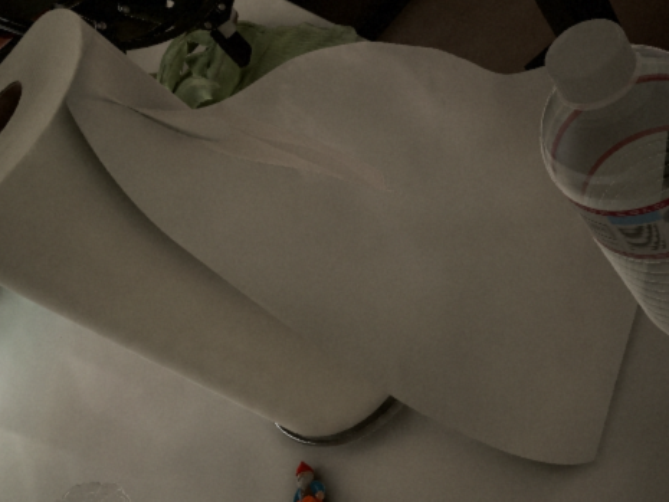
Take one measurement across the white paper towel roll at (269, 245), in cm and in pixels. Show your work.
True size ≈ 19.9 cm
Edges: (251, 411), (290, 59)
Size in the image = sqrt((290 - 251)^2 + (411 - 59)^2) = 354 px
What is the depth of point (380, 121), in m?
0.417
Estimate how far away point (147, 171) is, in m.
0.311
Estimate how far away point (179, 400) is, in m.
0.596
